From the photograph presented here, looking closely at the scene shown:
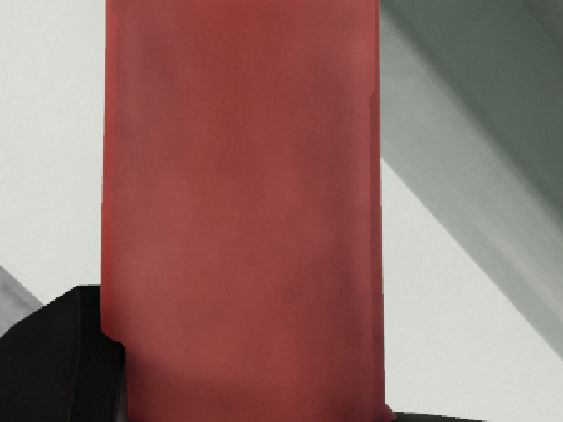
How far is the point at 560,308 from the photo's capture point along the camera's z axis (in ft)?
0.60

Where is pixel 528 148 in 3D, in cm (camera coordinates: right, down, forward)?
(3.1, -0.8, 18.2)

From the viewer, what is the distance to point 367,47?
100 mm

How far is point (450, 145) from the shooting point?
0.17 metres

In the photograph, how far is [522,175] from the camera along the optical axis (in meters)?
0.18

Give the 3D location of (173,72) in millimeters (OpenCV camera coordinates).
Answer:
(-7, -10, 100)

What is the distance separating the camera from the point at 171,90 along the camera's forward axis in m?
0.10

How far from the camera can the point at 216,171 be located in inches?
4.04

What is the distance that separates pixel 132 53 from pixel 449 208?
0.08 metres

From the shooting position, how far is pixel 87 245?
185mm

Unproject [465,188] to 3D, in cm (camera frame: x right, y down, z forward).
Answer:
(2.2, -0.3, 17.5)

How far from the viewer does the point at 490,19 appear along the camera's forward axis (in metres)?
0.20

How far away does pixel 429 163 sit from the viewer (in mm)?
173
